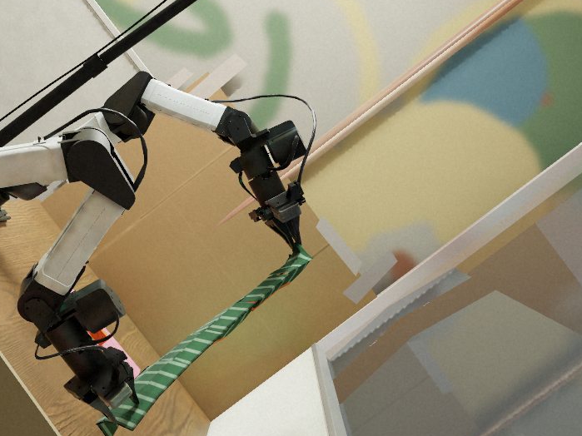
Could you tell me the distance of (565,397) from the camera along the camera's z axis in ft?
3.432

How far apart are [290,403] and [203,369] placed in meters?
0.460

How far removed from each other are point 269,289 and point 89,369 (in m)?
0.351

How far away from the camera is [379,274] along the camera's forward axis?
7.213 ft

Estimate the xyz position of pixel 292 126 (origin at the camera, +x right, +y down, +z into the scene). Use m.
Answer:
(0.003, -0.172, 1.474)

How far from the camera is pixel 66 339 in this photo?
122.8cm

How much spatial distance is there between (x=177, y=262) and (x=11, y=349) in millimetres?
807

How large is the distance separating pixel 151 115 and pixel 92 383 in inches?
24.32

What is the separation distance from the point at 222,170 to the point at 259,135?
0.712 m

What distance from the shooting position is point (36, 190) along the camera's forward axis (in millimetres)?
1605

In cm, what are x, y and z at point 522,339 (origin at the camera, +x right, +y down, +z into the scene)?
(39.1, 20.5, 132.4)

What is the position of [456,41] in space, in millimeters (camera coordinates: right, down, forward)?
(454, -486, 2164)

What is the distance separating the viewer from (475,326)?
1.539 meters

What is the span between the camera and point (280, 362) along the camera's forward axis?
2204 mm

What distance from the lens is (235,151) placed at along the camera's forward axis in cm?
217.5

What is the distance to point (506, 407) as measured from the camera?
1136 mm

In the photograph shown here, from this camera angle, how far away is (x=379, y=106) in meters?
2.174

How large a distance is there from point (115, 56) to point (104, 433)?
709mm
